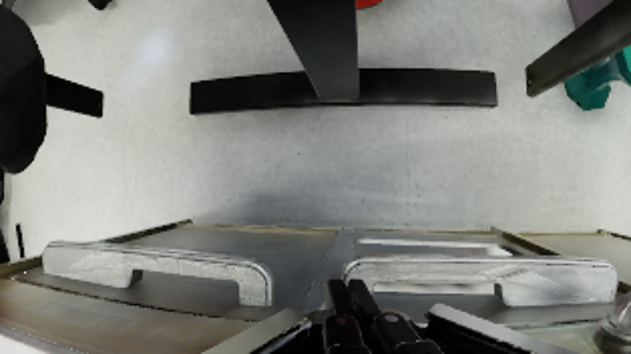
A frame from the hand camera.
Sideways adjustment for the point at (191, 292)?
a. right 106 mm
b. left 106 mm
b
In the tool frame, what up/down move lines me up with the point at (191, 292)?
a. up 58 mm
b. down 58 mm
b
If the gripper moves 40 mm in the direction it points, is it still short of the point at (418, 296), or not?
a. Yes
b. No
a
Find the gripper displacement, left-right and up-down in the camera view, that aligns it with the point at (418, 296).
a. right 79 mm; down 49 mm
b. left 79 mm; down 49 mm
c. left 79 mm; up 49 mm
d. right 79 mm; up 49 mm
a
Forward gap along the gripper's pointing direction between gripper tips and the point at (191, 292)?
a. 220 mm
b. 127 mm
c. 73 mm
b
